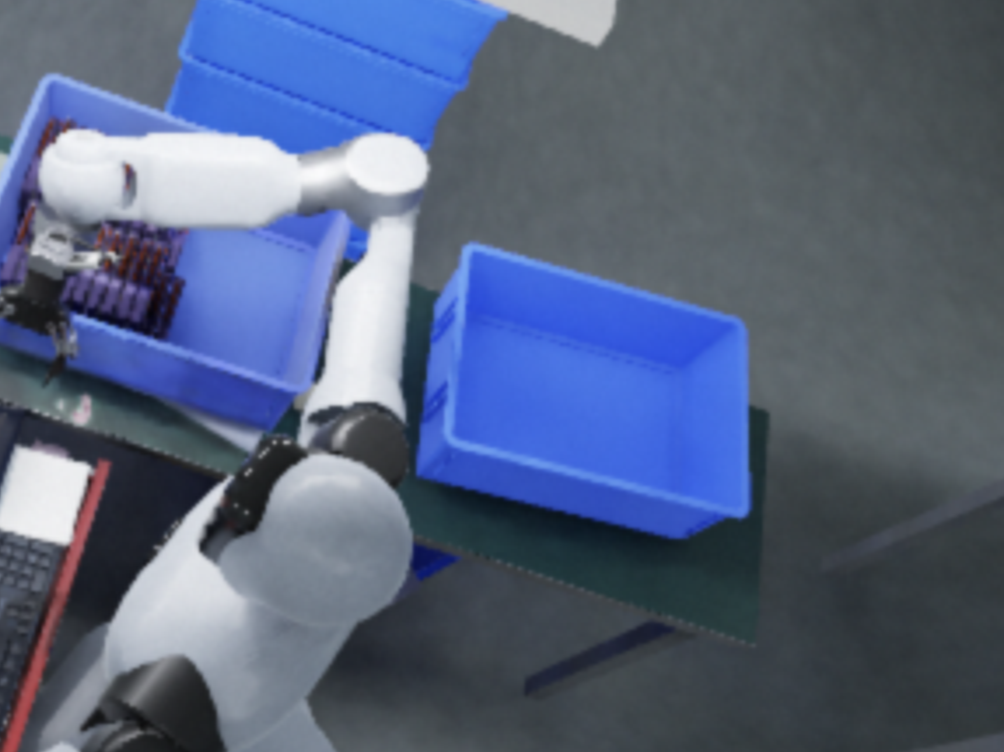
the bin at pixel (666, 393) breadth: 0.5 m
